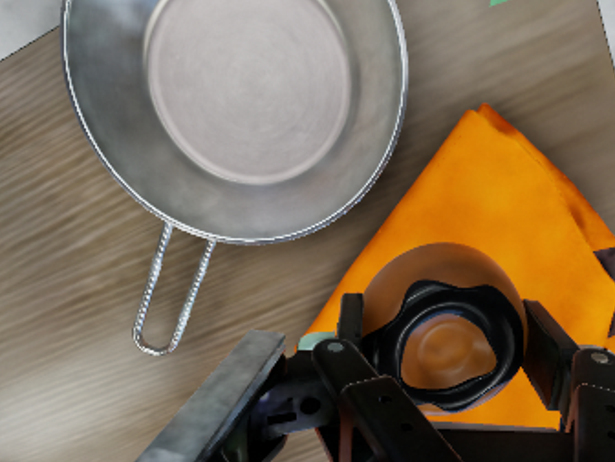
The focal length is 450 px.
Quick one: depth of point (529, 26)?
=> Somewhere near 0.187 m.
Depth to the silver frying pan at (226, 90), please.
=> 0.212 m from the camera.
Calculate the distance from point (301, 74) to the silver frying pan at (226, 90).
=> Best guess: 0.035 m.
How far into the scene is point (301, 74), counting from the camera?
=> It's 0.206 m away.
